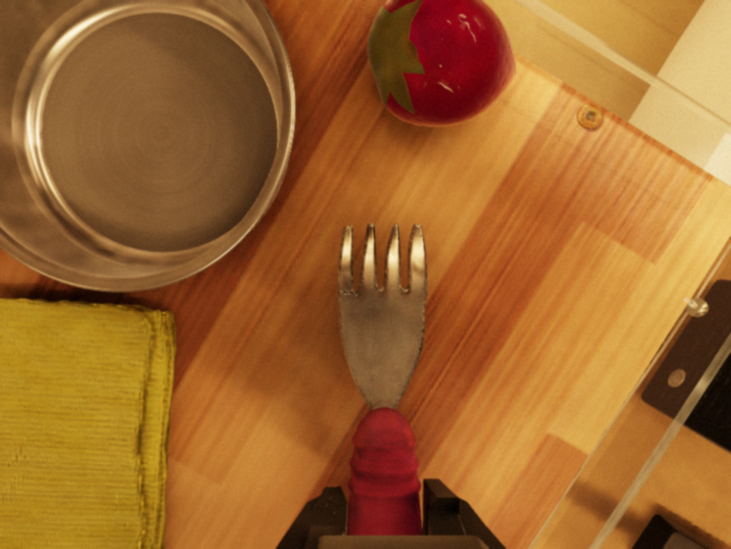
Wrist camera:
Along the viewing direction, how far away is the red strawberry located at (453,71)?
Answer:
119 mm or so.
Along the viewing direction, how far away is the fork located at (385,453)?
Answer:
125 mm or so.
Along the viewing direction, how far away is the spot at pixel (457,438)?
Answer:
164 mm or so.
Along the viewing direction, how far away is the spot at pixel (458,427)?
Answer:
164 mm or so.
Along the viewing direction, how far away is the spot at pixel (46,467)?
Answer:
156 mm or so.
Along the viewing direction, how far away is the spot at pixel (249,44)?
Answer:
152 mm or so.
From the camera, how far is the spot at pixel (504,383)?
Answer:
163 mm from the camera.
